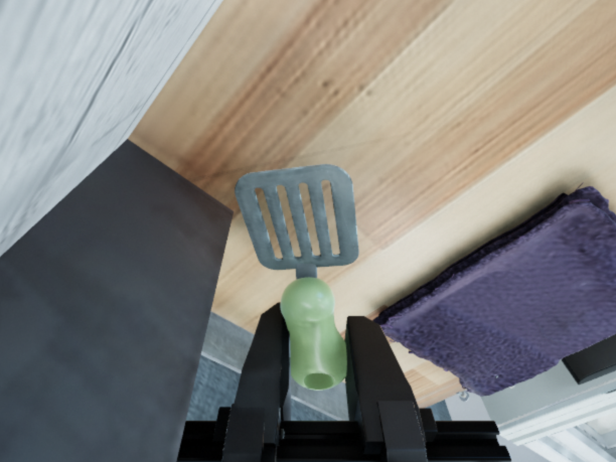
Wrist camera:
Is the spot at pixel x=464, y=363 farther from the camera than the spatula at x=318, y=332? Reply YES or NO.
YES.
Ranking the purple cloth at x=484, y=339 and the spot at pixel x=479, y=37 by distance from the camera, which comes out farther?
purple cloth at x=484, y=339
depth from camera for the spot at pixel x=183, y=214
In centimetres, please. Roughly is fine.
12
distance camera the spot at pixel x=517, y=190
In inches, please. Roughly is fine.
5
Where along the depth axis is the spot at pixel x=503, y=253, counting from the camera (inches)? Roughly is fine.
6
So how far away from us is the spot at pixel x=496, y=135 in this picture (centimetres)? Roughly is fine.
12
